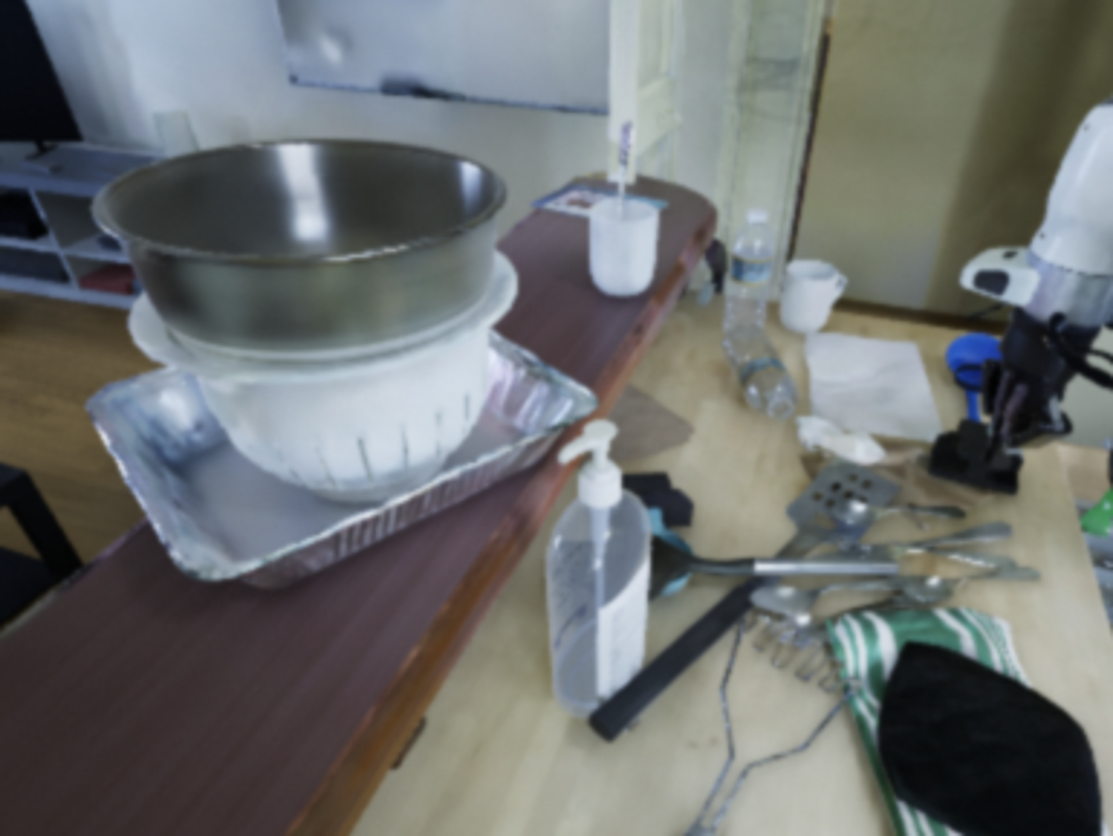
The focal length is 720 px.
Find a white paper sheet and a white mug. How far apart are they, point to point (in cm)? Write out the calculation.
White paper sheet: at (848, 389), depth ~ 103.6 cm
White mug: at (611, 238), depth ~ 84.5 cm
Offset in the image plane ~ 37.4 cm
Depth offset = 103.6 - 84.5 = 19.1 cm
Total distance = sqrt(offset in the image plane**2 + depth offset**2) = sqrt(37.4**2 + 19.1**2) = 42.0 cm
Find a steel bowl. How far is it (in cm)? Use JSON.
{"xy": [273, 235], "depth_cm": 59.2}
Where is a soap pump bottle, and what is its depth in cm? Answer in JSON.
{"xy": [576, 582], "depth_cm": 50.1}
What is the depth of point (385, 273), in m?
0.422
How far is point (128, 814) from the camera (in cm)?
37.8
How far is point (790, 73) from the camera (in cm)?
213.1
